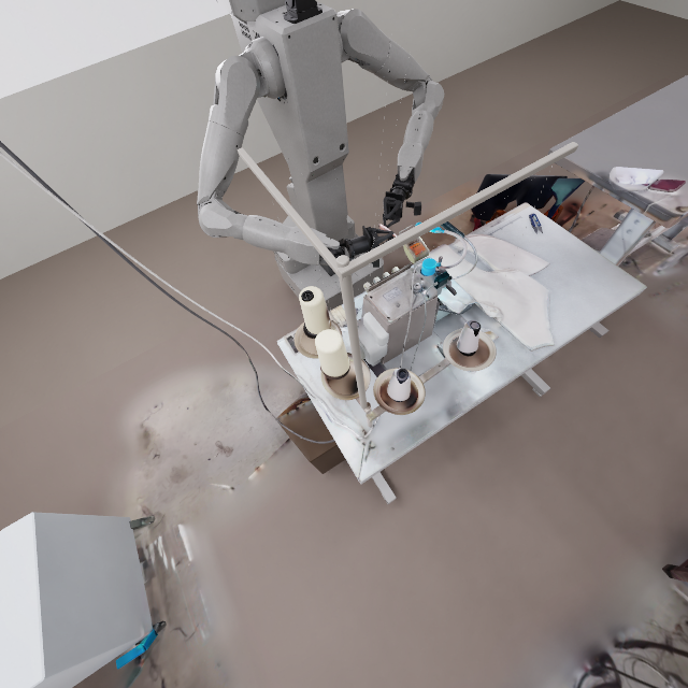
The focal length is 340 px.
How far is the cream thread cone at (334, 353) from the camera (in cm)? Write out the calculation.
Real span ≈ 6.7 cm
Opposite edges: (318, 357), (347, 351)
Span in the image = sqrt((347 - 318)^2 + (357 - 351)^2) = 30 px
Distance from the camera = focal length * real span / span in the image = 340 * 6.7 / 30 = 75.9 cm
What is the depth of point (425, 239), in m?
2.331
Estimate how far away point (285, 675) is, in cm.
131.1
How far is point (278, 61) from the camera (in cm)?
103.7
